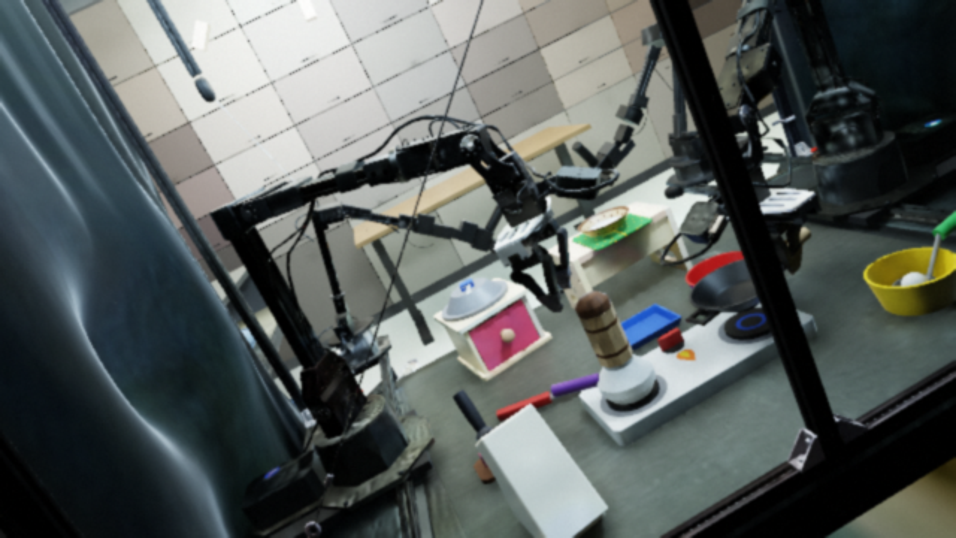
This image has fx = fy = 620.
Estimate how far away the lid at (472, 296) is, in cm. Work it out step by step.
Actual size ~ 13.2 cm
Opposite edges: (442, 312), (504, 281)
Size in pixels = sqrt((504 - 442)**2 + (312 - 281)**2) = 69 px
Depth = focal length * actual size / size in pixels = 620 * 13.2 / 69 = 118.6 cm
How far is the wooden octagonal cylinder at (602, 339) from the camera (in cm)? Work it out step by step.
Actual size ~ 4.5 cm
Opposite edges: (591, 345), (624, 330)
Size in pixels = sqrt((624 - 591)**2 + (345 - 330)**2) = 36 px
Depth = focal length * actual size / size in pixels = 620 * 4.5 / 36 = 77.5 cm
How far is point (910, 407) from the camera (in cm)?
60.2
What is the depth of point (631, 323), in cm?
103.5
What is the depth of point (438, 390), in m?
1.16
